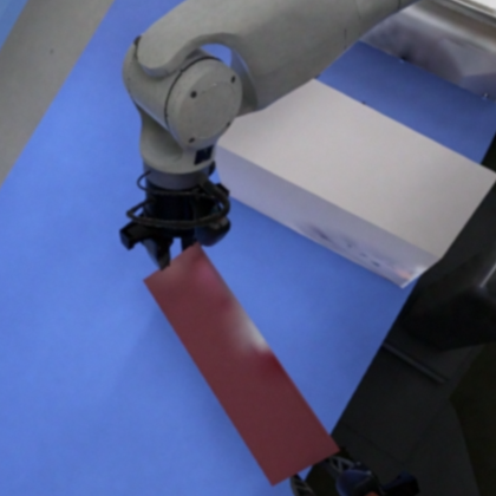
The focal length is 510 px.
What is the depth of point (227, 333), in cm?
62.7
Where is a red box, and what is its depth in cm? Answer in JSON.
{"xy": [197, 304], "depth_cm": 63.9}
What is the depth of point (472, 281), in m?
0.777
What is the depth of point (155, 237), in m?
0.595
